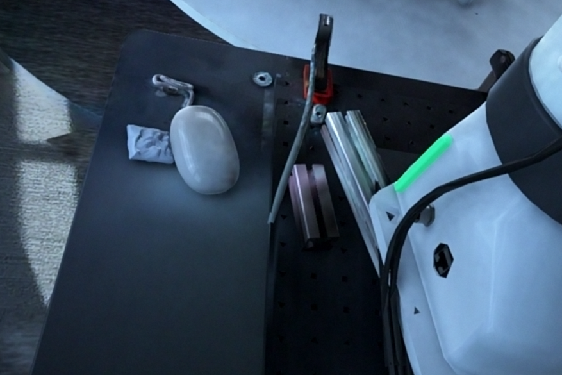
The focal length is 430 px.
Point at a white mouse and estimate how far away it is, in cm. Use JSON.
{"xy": [197, 131], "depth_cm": 35.6}
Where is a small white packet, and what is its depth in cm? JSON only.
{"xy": [152, 147], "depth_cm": 36.5}
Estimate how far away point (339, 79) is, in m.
0.463
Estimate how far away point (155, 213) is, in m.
0.349
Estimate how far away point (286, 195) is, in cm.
36.7
